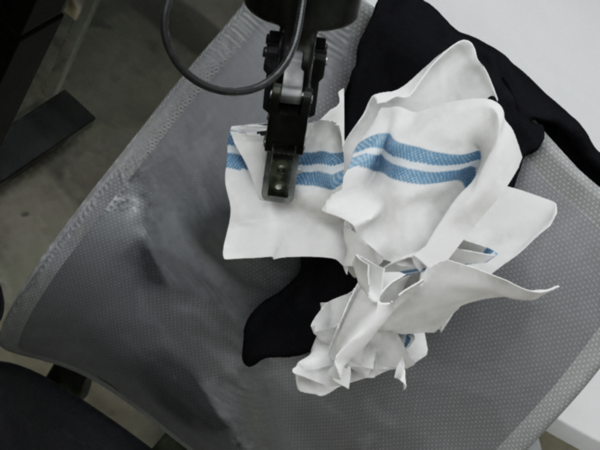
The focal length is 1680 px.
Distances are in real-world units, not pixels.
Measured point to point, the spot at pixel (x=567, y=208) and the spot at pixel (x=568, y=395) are 0.16 metres apart.
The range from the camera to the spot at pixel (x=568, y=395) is 1.43 metres.
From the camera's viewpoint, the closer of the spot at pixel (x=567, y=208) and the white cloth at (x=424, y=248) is the white cloth at (x=424, y=248).
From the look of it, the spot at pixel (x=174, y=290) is 1.57 metres from the camera.
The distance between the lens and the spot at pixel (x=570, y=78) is 1.93 metres.
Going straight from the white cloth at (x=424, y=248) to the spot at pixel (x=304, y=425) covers 0.55 metres.
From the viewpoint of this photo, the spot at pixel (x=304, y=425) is 1.60 metres away.
